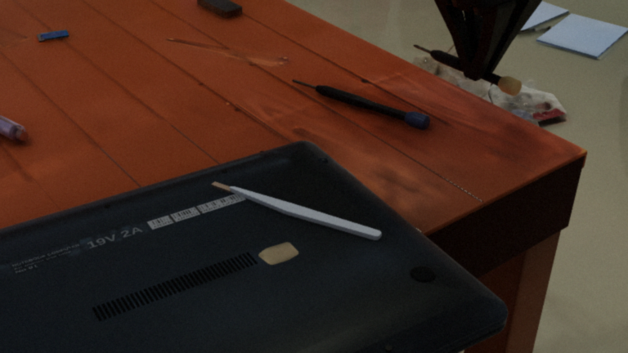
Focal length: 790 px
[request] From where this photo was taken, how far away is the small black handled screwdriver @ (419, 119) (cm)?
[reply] It's about 62.3 centimetres away.
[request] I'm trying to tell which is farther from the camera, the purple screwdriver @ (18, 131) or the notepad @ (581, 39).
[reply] The notepad, by depth.
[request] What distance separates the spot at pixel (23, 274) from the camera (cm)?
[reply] Somewhere near 43.8 centimetres.
